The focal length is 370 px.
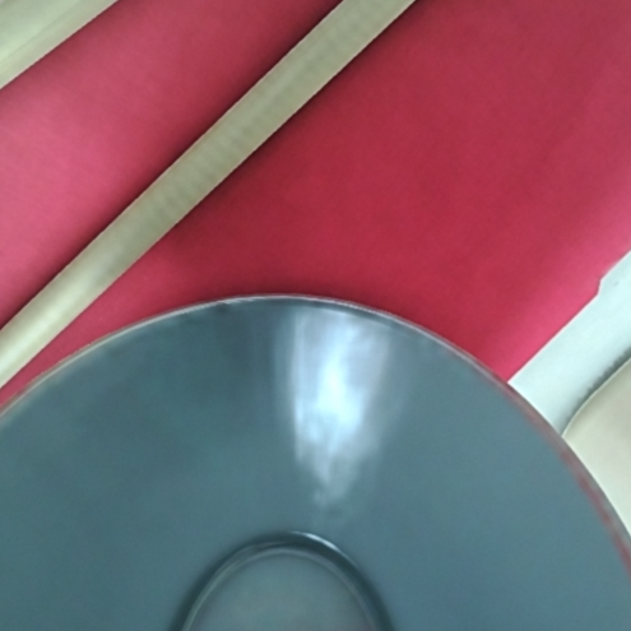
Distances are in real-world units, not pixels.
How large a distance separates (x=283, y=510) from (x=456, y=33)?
4.53 inches

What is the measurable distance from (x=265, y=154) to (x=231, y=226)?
1.4 cm

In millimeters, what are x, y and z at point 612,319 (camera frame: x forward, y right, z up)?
(113, 85, 0)

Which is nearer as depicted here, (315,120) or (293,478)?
(315,120)

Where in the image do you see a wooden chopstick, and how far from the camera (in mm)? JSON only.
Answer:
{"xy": [245, 120], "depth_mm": 52}

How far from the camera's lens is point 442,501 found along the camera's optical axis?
0.070m

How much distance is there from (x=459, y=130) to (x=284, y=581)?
0.118 meters

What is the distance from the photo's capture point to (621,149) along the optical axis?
0.078 metres

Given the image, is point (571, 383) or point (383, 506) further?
point (571, 383)

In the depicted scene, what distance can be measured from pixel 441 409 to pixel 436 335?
13 mm

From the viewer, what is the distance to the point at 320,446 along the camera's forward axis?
90 millimetres

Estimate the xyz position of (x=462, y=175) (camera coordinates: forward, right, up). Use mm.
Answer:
(73, 28, 28)

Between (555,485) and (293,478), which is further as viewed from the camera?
(293,478)

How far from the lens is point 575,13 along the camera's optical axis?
6.2 centimetres

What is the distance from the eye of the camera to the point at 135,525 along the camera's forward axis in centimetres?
7.6

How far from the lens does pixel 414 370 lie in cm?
6.7

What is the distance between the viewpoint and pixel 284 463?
0.095 metres

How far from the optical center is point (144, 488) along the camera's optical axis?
0.249 feet
